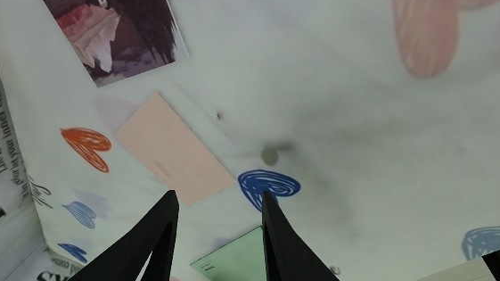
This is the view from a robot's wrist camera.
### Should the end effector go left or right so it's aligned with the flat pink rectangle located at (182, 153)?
Left, as far as I can tell.

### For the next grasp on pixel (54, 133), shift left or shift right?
Left!

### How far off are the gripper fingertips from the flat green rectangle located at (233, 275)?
About 35.8 centimeters.

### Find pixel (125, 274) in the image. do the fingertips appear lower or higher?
The fingertips are higher in the image.

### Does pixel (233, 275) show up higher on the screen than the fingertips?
No.

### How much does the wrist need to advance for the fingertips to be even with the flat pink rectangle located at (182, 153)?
Approx. 14.8 centimeters.

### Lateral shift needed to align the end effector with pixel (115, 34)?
11.0 centimeters left.

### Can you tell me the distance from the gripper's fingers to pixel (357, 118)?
16.3 centimeters from the fingertips.

